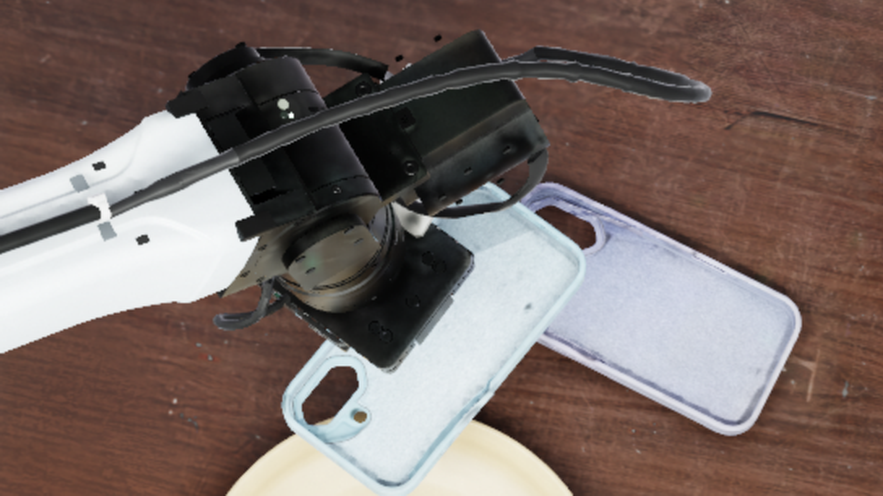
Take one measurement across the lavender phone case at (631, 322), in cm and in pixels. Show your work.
Physical size ≈ 7.7 cm
Edges: (605, 375), (674, 239)
Size in pixels = √((674 - 605)² + (375 - 239)²) = 153 px
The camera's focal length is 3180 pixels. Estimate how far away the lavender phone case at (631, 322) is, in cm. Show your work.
Depth = focal length · physical size / size in pixels = 3180 · 7.7 / 153 = 160.0 cm
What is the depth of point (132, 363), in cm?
155.0
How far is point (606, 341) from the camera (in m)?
1.561
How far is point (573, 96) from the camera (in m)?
1.607
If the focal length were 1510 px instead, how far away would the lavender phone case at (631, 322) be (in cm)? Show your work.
Depth = focal length · physical size / size in pixels = 1510 · 7.7 / 153 = 76.0 cm
